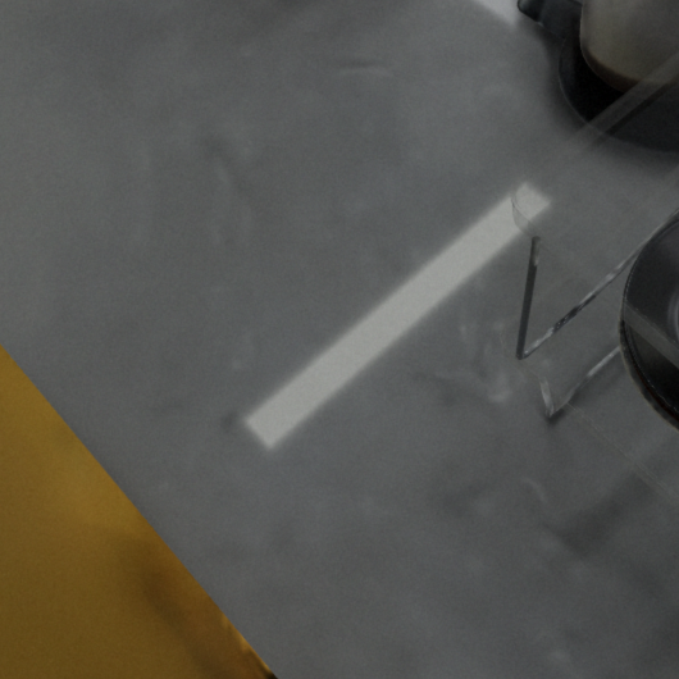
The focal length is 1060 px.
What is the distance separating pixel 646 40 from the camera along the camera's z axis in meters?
0.785

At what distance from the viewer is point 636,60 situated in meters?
0.805

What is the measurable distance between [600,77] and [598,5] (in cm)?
6.9

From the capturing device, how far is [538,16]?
91.5cm

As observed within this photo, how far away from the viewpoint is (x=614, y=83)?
2.761ft

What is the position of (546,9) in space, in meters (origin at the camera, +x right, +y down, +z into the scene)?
(0.176, -0.282, 0.910)

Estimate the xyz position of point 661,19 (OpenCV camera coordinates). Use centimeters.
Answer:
(23.0, -22.9, 76.6)

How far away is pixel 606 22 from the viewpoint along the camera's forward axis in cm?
79.7

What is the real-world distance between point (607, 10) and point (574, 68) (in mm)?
90

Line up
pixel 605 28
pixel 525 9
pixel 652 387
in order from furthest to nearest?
1. pixel 525 9
2. pixel 605 28
3. pixel 652 387

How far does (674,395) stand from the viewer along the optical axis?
0.588 metres

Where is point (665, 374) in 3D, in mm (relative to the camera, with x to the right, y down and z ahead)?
(179, 19, 596)

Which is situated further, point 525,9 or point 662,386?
point 525,9

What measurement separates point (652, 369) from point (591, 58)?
13.68 inches

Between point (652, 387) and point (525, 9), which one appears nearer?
point (652, 387)

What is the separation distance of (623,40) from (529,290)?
1.049 feet

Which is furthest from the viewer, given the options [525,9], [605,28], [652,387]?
[525,9]

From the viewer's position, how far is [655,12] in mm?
763

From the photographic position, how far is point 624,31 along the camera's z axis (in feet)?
2.589

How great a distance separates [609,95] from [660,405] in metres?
0.354

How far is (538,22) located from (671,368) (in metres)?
0.431

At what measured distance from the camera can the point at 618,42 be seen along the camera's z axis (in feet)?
2.630
